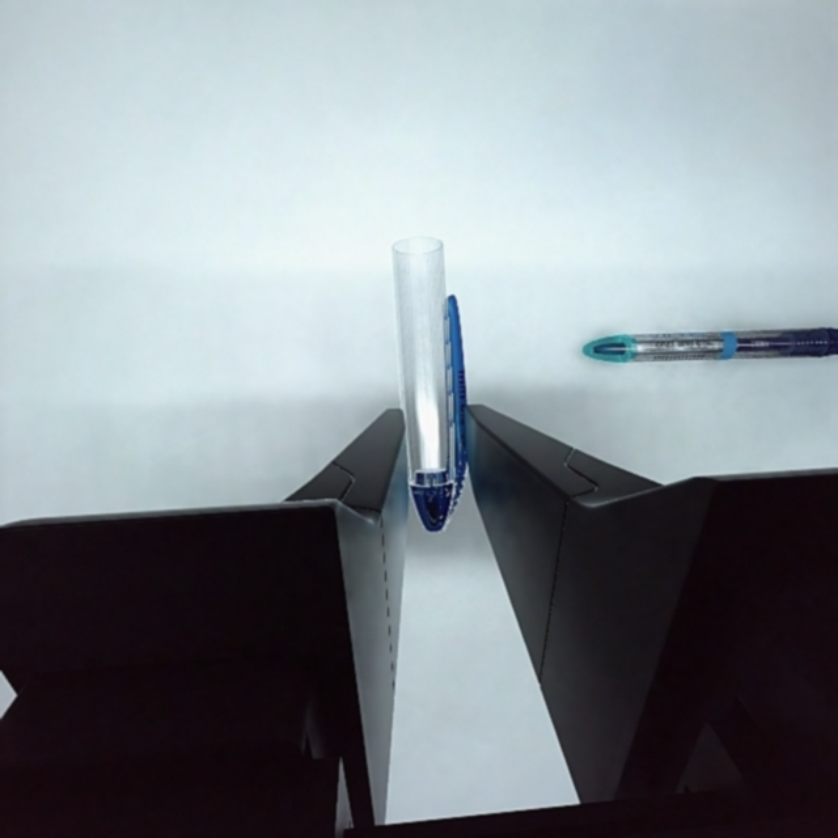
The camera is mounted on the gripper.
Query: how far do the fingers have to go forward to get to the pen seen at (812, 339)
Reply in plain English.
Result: The axial distance from the jaws to the pen seen at (812, 339) is 4.7 centimeters.
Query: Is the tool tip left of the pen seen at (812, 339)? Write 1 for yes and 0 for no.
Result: 1
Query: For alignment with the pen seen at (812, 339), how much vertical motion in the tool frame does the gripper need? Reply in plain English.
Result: In the gripper frame, the vertical correction needed to align with the pen seen at (812, 339) is 0.4 centimeters up.
